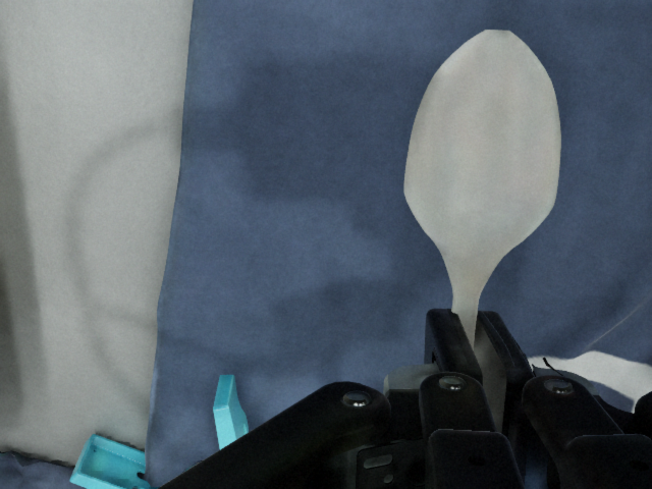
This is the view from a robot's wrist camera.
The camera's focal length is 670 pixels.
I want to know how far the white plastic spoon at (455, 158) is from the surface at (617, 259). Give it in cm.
12.6
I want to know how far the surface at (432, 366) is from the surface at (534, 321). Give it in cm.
12.5
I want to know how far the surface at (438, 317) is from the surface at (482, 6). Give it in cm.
9.5
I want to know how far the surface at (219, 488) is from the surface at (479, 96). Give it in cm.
8.8
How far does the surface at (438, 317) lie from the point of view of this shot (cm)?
15.9
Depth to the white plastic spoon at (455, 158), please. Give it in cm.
14.1
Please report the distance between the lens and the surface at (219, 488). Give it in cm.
9.4
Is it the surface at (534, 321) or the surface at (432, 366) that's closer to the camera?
surface at (432, 366)
